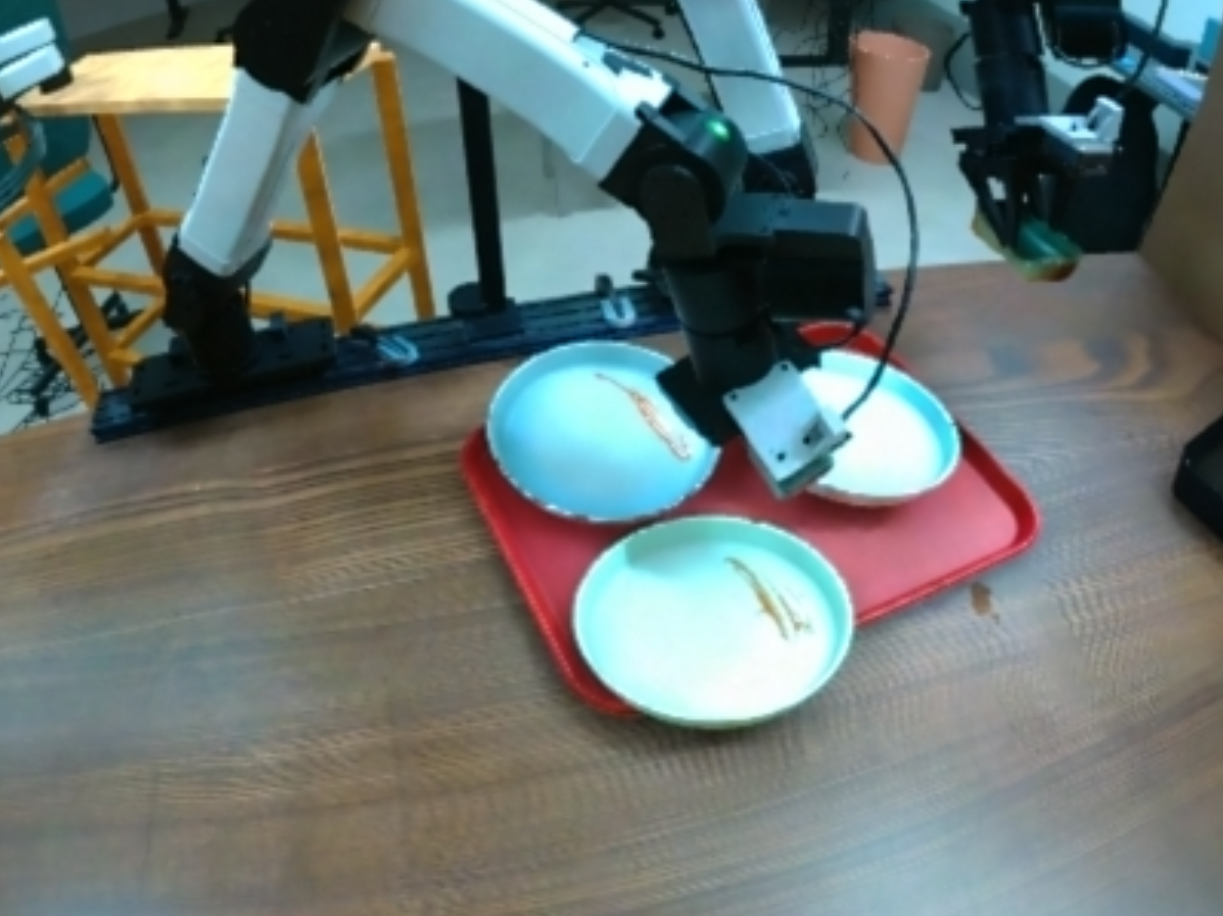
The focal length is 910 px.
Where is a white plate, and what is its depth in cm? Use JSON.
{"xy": [700, 620], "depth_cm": 60.3}
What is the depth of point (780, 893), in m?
0.49
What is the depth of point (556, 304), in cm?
83.0
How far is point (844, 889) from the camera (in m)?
0.49
